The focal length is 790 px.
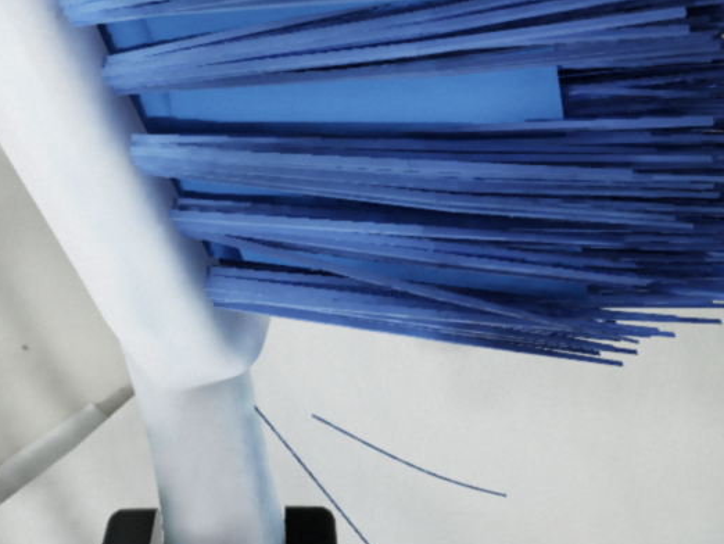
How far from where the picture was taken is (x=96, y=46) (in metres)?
0.065

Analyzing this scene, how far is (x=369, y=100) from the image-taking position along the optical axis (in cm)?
6.6

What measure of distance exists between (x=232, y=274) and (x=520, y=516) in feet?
0.968

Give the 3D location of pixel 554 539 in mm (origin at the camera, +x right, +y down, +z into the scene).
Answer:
(78, 109, 350)

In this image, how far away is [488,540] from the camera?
353mm

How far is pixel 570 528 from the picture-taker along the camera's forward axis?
346mm

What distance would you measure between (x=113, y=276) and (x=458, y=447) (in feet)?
0.877

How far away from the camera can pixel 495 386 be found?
305 mm

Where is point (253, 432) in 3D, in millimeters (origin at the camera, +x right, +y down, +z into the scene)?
(-13, 18, 92)

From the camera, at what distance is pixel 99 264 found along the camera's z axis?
7.0 centimetres

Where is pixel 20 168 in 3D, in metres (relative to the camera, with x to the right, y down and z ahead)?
(-0.030, -0.009, 0.065)

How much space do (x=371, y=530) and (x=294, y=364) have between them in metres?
0.087

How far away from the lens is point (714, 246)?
67mm

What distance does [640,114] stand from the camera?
68mm

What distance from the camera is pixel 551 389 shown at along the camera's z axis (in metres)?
0.304

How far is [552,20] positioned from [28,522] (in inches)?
12.46
